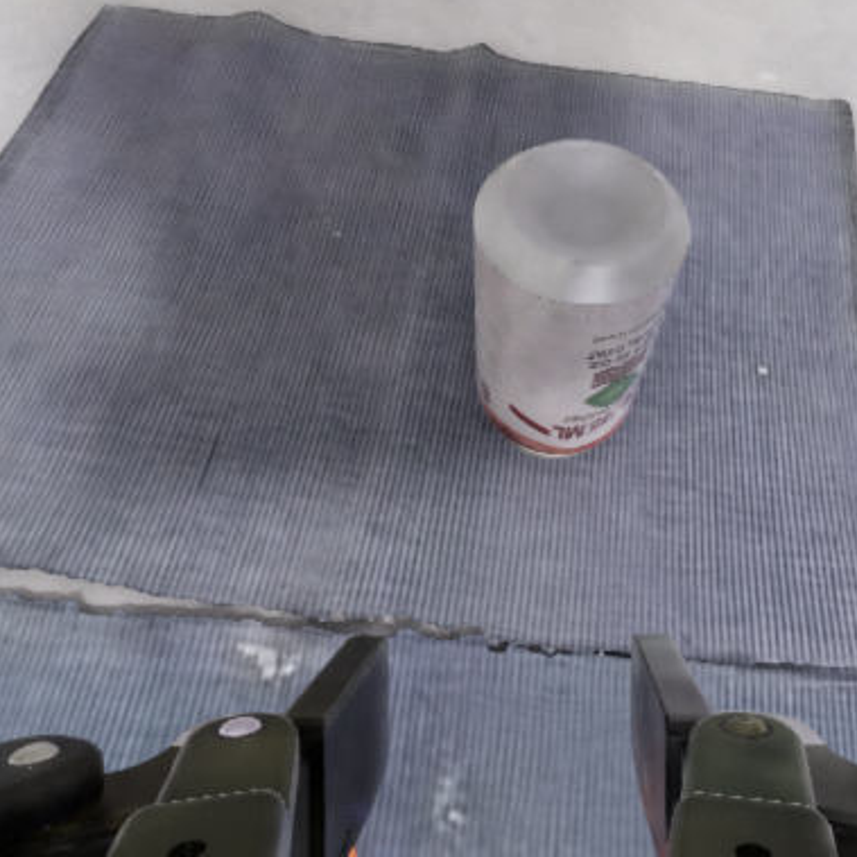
claw tip to the spot at (x=48, y=729) distance: 21.2 centimetres
the spot at (x=236, y=500) ahead of fingertips along the approach axis: 16.6 centimetres
side offset from the gripper to the spot at (x=236, y=500): 11.6 centimetres left
the spot at (x=828, y=514) side-to-side offset from the jaws: 12.6 centimetres right
